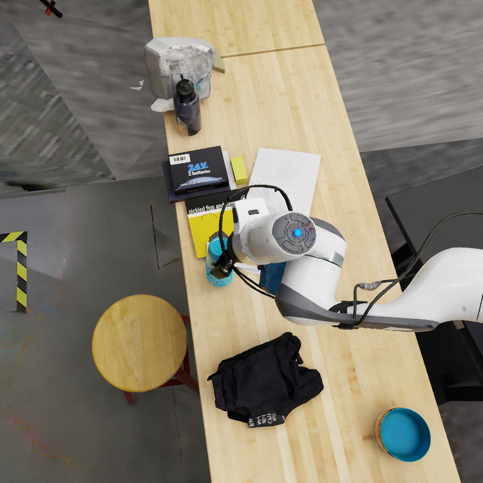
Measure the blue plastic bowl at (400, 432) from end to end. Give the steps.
Physical size ~ 11.5 cm
Opposite edges: (384, 446), (427, 424)
Size in the image = sqrt((427 - 384)**2 + (446 - 424)**2) = 48 px
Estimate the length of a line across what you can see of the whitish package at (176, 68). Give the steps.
Physical size ~ 19.3 cm
Opposite edges: (146, 68), (212, 69)
Size in the image = sqrt((212 - 146)**2 + (69 - 68)**2) = 66 px
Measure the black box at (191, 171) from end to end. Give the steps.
Physical size ~ 16.2 cm
Opposite edges: (171, 175), (225, 165)
Size in the image = sqrt((225 - 171)**2 + (175 - 165)**2) = 55 px
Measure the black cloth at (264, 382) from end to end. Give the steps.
Physical size ~ 19.7 cm
Opposite edges: (249, 349), (282, 423)
Size in the image = sqrt((282 - 249)**2 + (423 - 349)**2) = 81 px
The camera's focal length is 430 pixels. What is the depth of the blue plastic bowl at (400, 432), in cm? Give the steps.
Depth = focal length * physical size / size in the image = 430 * 11.5 / 48 = 103.0 cm
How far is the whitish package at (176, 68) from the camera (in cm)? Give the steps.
Depth = focal length * physical size / size in the image = 430 * 19.3 / 66 = 125.7 cm
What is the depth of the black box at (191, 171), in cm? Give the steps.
Depth = focal length * physical size / size in the image = 430 * 16.2 / 55 = 126.7 cm
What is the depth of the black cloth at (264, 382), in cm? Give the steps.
Depth = focal length * physical size / size in the image = 430 * 19.7 / 81 = 104.6 cm
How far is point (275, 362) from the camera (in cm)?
102.2
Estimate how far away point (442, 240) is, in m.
1.310
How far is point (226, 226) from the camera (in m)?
1.255
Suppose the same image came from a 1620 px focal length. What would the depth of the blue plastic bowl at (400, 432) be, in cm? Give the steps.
Depth = focal length * physical size / size in the image = 1620 * 11.5 / 48 = 388.1 cm
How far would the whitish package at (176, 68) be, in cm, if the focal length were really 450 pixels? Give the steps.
Depth = focal length * physical size / size in the image = 450 * 19.3 / 66 = 131.6 cm
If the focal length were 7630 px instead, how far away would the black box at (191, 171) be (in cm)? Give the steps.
Depth = focal length * physical size / size in the image = 7630 * 16.2 / 55 = 2247.4 cm
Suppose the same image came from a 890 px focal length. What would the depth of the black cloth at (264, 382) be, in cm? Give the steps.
Depth = focal length * physical size / size in the image = 890 * 19.7 / 81 = 216.5 cm
